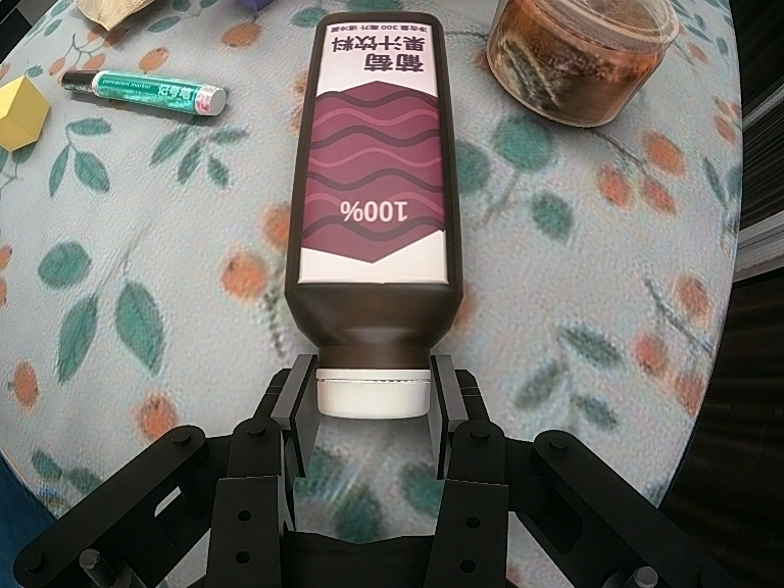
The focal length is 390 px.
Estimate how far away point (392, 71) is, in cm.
12.6
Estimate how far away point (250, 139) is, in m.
0.170
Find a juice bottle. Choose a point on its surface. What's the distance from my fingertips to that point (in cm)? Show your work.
Where the fingertips would meet: at (373, 388), depth ≈ 12.6 cm
Juice bottle: at (357, 276), depth ≈ 11.1 cm
Forward = object depth − fingertip depth = 11.1 − 12.6 = -1.5 cm
Right of the fingertips ≈ -0.4 cm
Down from the fingertips ≈ -3.6 cm
Straight-line distance = √(forward² + right² + down²) = √((-1.5)² + (-0.4)² + (-3.6)²) = 3.9 cm
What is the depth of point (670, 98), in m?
0.183
